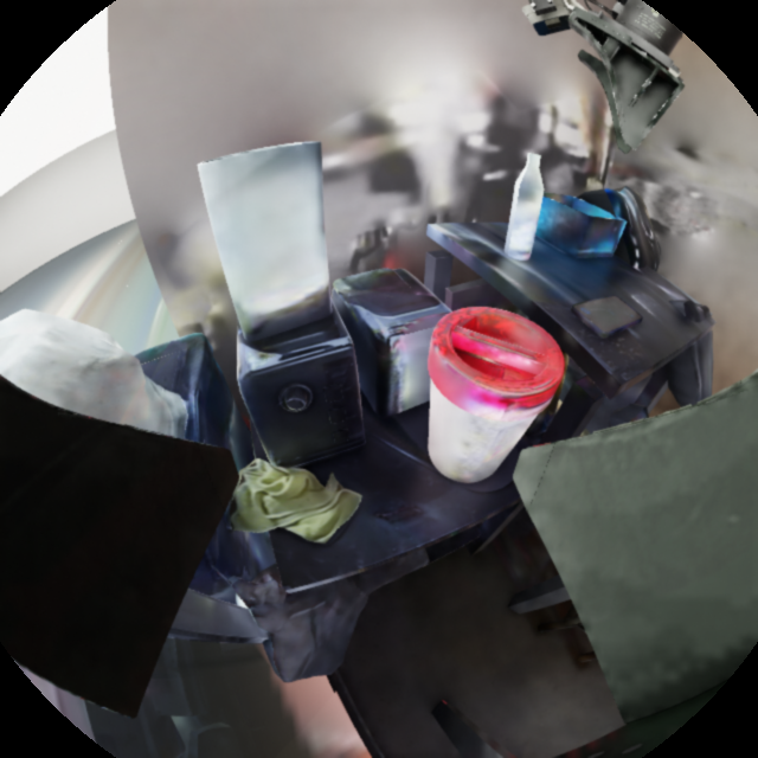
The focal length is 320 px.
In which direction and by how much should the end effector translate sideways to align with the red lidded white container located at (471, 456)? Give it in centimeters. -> 12.6 centimeters right
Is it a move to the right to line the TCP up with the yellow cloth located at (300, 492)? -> No
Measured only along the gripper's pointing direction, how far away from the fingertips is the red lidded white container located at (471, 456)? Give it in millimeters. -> Approximately 255 millimeters
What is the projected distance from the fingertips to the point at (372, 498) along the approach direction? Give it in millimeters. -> Approximately 276 millimeters
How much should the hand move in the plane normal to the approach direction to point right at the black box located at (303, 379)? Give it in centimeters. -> 9.7 centimeters left, 12.1 centimeters down
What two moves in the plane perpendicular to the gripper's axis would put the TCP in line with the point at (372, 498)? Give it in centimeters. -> 0.9 centimeters left, 31.2 centimeters down
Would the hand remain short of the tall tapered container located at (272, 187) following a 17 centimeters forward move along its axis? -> Yes
